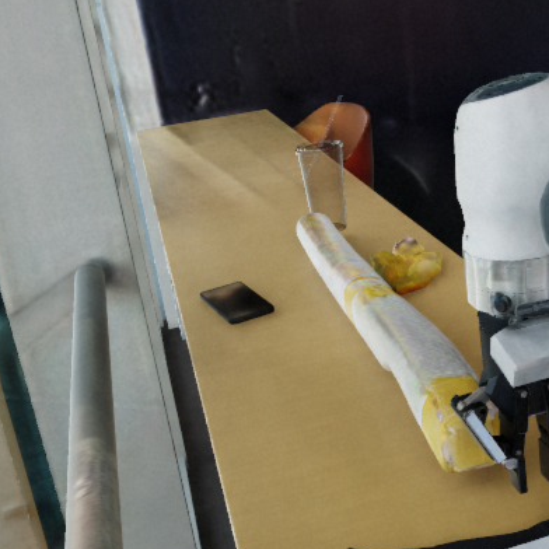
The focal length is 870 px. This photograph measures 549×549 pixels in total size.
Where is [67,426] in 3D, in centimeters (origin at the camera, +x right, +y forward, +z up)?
(-26.0, 115.0, -19.3)

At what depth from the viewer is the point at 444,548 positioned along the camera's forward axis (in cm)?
73.5

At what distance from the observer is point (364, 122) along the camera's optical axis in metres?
2.55

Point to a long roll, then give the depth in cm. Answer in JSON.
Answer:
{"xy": [412, 336], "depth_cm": 95.6}

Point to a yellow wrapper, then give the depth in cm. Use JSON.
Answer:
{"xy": [405, 261], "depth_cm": 135.6}

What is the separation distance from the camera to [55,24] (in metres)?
1.00

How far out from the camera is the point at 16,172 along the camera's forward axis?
104.0cm

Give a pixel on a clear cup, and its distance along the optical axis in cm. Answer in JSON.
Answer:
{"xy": [320, 189], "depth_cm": 159.0}

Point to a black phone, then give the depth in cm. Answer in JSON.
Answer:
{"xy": [235, 304], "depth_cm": 133.5}

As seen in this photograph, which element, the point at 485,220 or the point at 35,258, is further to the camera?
the point at 35,258

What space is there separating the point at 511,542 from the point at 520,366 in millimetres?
206

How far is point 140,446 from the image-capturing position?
3.865 ft

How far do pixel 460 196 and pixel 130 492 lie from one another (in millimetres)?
718

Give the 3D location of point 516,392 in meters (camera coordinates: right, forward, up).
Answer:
(0.201, 0.710, -0.099)

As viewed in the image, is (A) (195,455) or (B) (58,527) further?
(A) (195,455)

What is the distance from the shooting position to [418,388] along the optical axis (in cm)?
86.6

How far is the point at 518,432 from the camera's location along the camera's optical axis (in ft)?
2.36

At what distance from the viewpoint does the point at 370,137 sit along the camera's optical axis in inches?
96.95

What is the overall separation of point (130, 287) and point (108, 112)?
1015 mm

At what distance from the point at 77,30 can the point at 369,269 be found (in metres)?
0.51

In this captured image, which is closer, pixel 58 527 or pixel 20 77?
pixel 20 77
